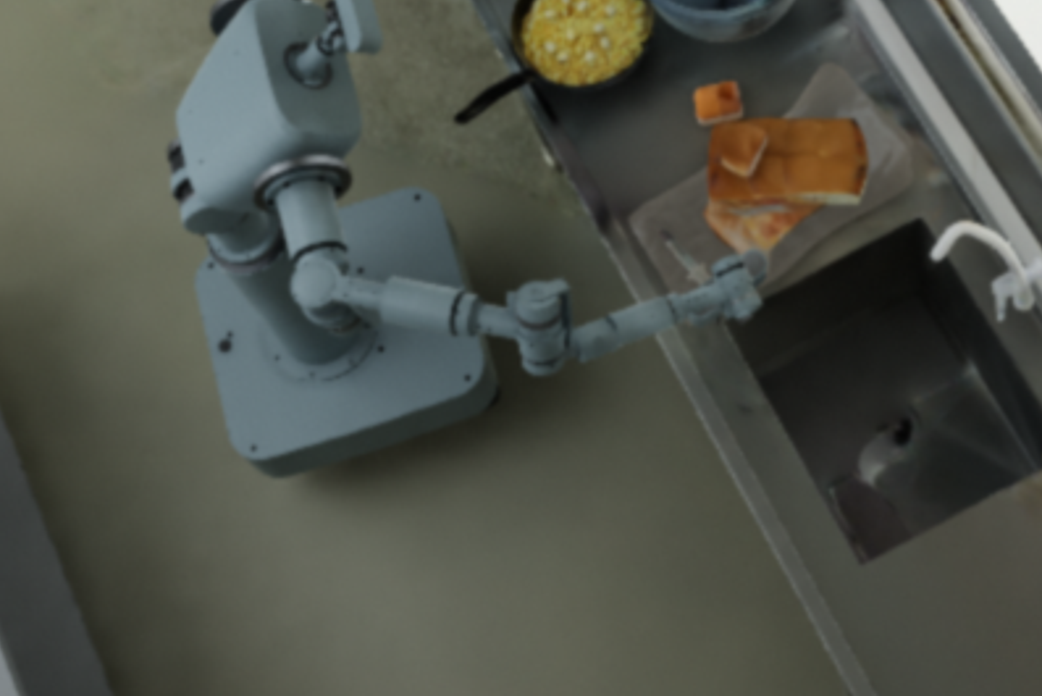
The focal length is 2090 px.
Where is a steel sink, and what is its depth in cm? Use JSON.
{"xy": [859, 387], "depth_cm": 393.7}
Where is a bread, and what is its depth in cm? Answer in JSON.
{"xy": [728, 227], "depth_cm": 373.6}
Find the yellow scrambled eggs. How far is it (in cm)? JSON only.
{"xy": [576, 72], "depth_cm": 387.4}
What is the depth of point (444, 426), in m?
4.66
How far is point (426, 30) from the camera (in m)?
5.03
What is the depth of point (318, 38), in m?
3.40
